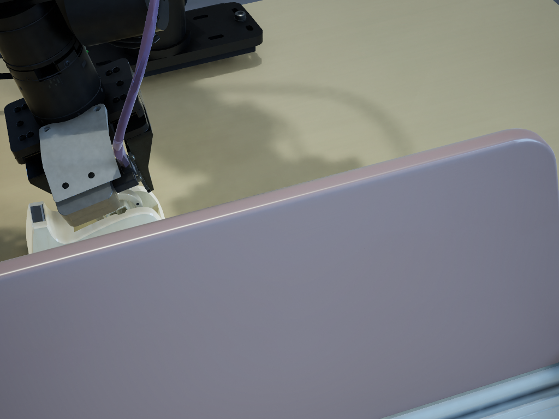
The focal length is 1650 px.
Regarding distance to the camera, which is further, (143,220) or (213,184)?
(213,184)

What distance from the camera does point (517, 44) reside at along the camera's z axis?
5.229 feet

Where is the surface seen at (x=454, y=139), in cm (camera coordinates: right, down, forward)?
(15.5, -6.2, 146.5)

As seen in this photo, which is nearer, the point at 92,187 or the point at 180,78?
the point at 92,187

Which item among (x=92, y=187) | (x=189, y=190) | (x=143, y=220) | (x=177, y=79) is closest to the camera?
(x=92, y=187)

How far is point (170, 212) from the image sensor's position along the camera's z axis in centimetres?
138.4

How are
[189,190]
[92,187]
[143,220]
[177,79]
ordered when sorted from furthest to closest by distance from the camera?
[177,79] > [189,190] > [143,220] > [92,187]

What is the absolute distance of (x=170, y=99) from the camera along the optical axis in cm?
152.2

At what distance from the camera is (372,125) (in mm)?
1484

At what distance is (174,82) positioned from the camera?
1545 millimetres

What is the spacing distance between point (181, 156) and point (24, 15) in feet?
1.06

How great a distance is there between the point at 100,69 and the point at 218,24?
320 millimetres

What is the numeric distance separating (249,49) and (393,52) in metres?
0.14

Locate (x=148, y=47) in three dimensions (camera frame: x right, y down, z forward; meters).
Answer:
(-0.086, -0.107, 1.090)

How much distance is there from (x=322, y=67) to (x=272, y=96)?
0.07 meters

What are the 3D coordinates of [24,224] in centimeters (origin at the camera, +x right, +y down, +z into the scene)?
(-21.2, 1.2, 137.2)

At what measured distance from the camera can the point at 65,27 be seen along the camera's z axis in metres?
1.18

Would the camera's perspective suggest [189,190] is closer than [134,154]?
No

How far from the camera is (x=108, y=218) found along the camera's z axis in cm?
129.7

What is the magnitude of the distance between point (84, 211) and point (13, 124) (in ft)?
0.35

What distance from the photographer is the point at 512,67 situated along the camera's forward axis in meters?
1.56

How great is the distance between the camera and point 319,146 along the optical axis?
57.45 inches

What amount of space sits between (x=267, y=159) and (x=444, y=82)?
0.21 meters
